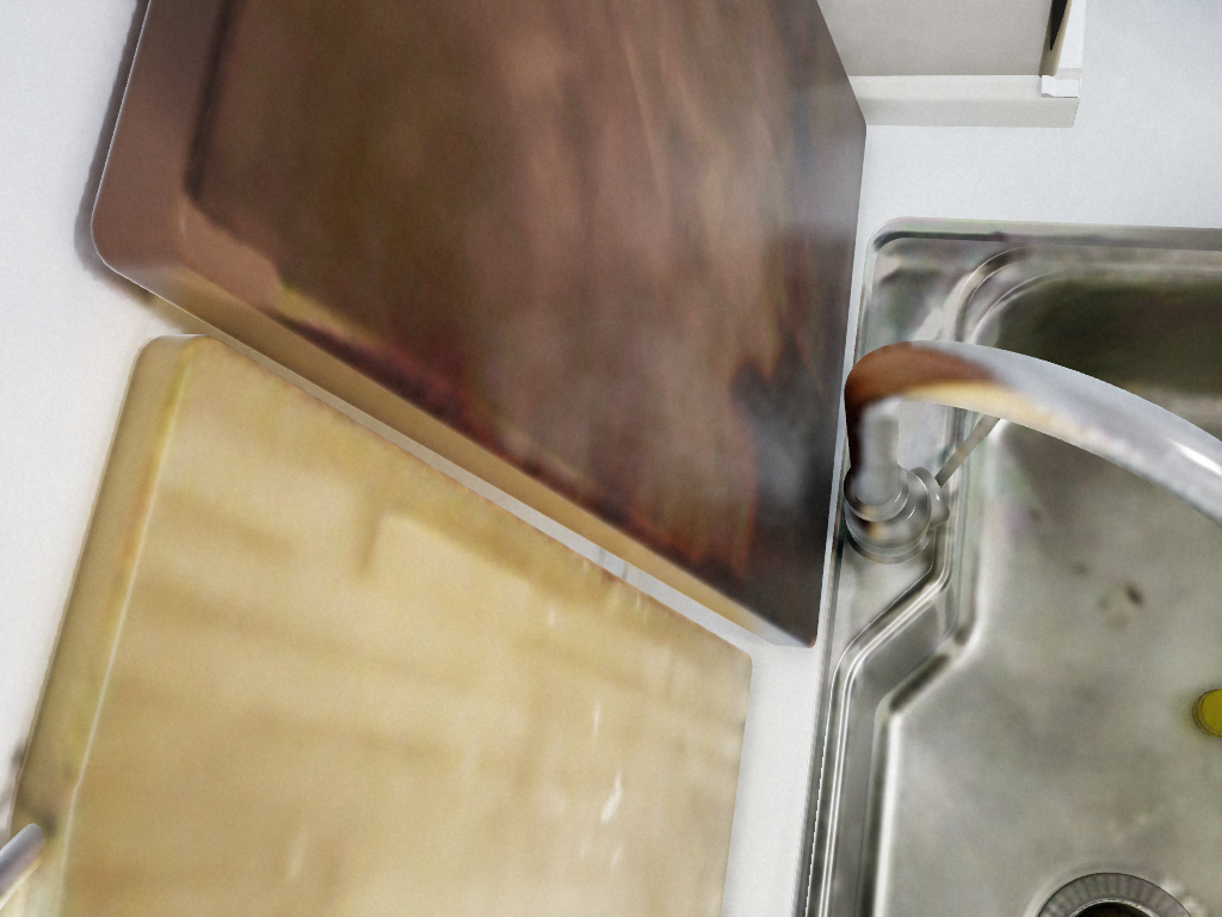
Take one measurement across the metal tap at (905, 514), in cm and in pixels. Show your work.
Actual size ≈ 5.9 cm
Opposite edges: (844, 514), (949, 514)
Apparent size = 949 - 844 = 105 px
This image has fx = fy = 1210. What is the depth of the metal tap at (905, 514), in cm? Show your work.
Depth = focal length × actual size / apparent size = 1210 × 5.9 / 105 = 68.0 cm
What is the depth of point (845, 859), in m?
0.705
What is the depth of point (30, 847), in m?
0.237
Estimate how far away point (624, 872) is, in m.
0.507
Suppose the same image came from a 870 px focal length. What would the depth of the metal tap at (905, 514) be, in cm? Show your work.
Depth = focal length × actual size / apparent size = 870 × 5.9 / 105 = 48.9 cm
